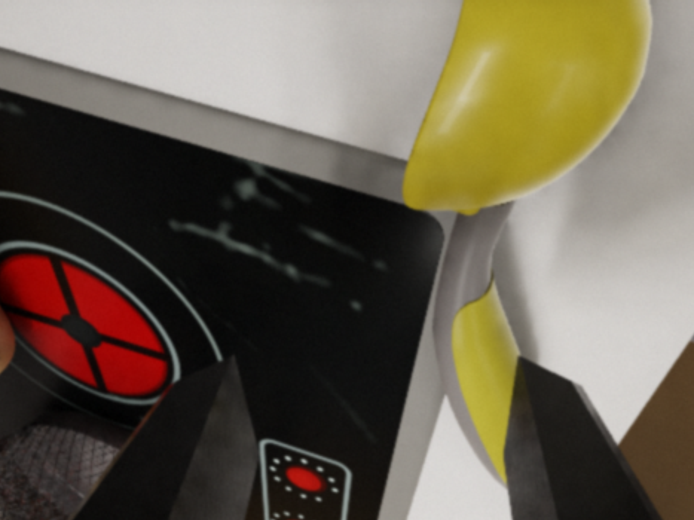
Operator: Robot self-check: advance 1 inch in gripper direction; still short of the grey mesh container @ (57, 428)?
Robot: yes
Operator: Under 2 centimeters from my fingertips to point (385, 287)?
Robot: no
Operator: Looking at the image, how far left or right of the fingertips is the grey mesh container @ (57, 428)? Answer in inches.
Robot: left 4.8 inches
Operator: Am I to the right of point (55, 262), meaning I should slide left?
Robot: yes
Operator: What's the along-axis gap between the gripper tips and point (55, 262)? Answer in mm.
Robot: 71 millimeters
